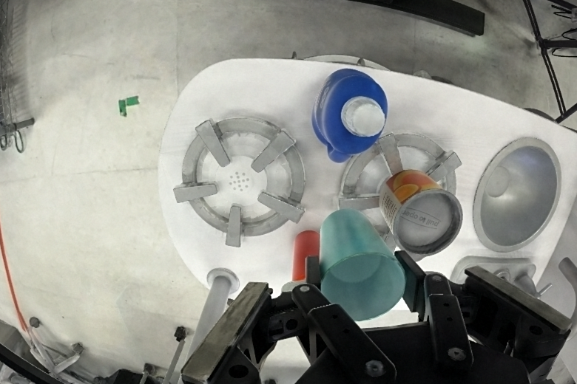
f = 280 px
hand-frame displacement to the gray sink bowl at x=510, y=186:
28.5 cm to the right, 3.0 cm up, 19.8 cm forward.
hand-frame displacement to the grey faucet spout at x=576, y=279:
27.1 cm to the right, 4.0 cm down, 2.5 cm forward.
